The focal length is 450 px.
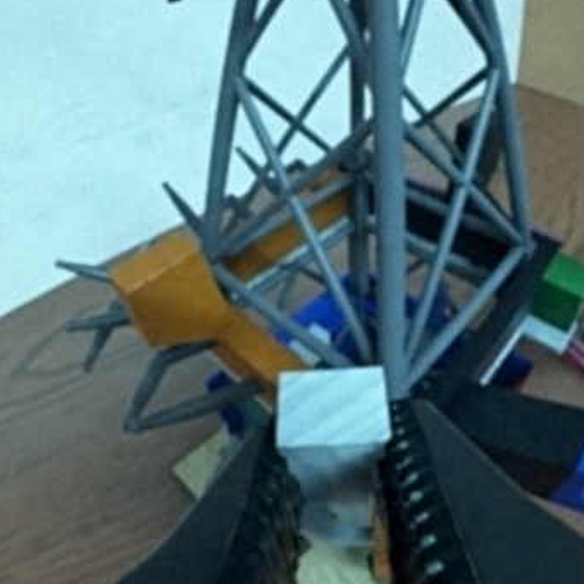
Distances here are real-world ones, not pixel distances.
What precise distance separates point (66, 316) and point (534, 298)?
0.442 meters

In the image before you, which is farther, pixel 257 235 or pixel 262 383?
pixel 257 235

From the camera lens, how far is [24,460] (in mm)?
320

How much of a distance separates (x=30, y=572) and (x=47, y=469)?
0.089 m

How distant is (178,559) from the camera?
0.126 ft

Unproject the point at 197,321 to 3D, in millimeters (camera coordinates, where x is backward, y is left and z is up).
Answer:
(-132, 28, -9)

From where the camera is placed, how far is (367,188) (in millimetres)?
201

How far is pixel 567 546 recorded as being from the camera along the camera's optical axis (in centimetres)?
2.9

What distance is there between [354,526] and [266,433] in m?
0.052

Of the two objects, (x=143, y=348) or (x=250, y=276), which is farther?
(x=143, y=348)

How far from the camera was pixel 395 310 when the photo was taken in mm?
98

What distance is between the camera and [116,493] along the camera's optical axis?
0.984 feet

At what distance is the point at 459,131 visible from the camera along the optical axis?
158 mm

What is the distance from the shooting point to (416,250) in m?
0.194

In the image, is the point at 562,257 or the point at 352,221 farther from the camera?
the point at 352,221

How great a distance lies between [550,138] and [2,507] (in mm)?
852

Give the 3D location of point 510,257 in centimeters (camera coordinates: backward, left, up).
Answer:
(-14.3, -7.6, 1.1)
